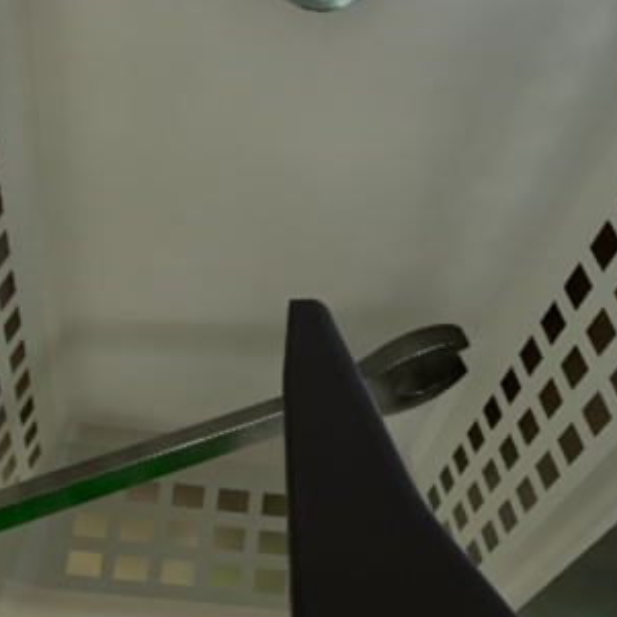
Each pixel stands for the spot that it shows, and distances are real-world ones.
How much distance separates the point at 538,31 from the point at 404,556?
0.114 m

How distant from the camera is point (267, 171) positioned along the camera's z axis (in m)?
0.172

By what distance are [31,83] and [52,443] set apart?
12.2cm

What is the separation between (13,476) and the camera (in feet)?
0.747

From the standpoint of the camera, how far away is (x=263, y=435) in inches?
7.92

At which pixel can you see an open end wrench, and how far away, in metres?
[130, 472], 0.190 metres

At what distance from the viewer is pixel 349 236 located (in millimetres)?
187

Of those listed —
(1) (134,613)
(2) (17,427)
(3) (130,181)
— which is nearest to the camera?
(3) (130,181)

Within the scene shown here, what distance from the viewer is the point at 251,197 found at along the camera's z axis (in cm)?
17.8

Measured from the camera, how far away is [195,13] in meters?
0.143

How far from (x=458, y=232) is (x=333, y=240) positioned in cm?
2.5

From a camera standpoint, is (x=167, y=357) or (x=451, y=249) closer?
(x=451, y=249)

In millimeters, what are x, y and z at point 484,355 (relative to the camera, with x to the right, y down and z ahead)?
(39, 10, 208)

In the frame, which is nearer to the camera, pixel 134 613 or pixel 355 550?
pixel 355 550

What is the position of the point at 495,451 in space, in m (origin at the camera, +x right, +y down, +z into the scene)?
(0.042, 0.032, 0.210)

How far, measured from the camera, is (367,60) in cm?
14.9

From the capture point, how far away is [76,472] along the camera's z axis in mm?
185

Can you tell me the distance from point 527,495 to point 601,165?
0.158 m
